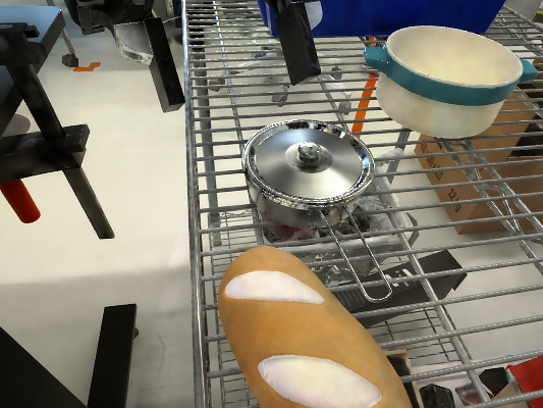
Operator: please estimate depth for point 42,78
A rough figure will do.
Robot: roughly 177 centimetres
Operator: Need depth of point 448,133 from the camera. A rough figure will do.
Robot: roughly 35 centimetres
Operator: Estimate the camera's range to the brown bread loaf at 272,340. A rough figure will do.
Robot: roughly 17 centimetres
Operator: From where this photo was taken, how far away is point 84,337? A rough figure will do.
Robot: roughly 94 centimetres
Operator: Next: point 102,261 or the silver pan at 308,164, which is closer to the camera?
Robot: the silver pan at 308,164
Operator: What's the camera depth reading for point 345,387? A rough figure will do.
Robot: roughly 15 centimetres
